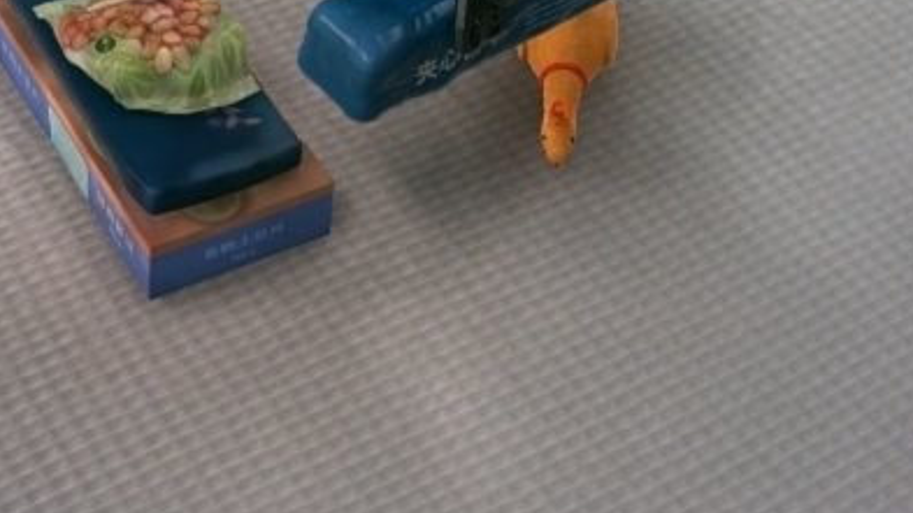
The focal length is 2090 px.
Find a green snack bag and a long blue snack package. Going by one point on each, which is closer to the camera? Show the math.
Green snack bag: pixel (152, 52), depth ≈ 97.6 cm
Long blue snack package: pixel (365, 77), depth ≈ 87.6 cm
Compare the depths: 87.6 < 97.6
Closer: long blue snack package
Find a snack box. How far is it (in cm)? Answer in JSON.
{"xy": [310, 189], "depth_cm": 96.8}
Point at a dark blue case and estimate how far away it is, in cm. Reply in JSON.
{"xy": [200, 159], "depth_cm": 95.5}
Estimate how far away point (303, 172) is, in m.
0.98
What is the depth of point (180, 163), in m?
0.95
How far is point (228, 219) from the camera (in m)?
0.95
